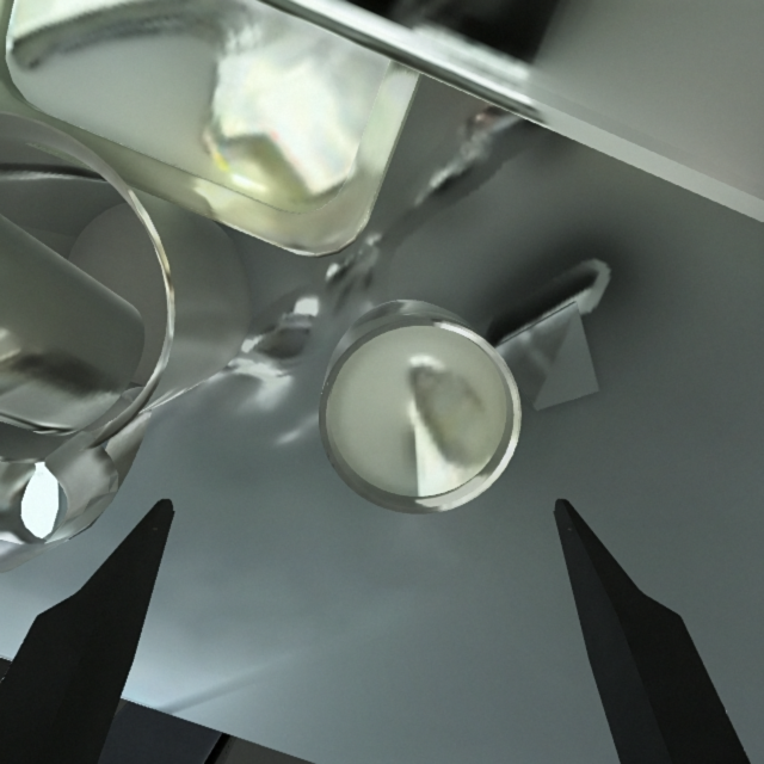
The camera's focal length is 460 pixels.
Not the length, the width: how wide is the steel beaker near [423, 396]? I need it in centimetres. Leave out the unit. 9.1
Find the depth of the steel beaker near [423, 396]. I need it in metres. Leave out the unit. 0.201
